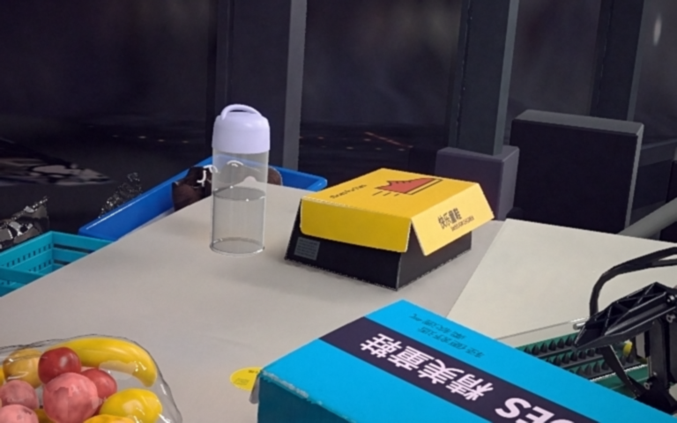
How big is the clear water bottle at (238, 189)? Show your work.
Real span: about 11.8 cm
Edge pixels: (235, 257), (240, 153)
Apparent span = sqrt((240 - 235)^2 + (257 - 153)^2) = 104 px
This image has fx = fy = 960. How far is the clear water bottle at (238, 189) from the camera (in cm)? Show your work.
Depth = focal length * real span / apparent span = 960 * 11.8 / 104 = 108.9 cm
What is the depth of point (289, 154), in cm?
210.5
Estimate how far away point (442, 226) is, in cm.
103.1
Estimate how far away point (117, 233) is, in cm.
157.8
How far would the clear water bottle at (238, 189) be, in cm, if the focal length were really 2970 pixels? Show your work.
Depth = focal length * real span / apparent span = 2970 * 11.8 / 104 = 337.0 cm
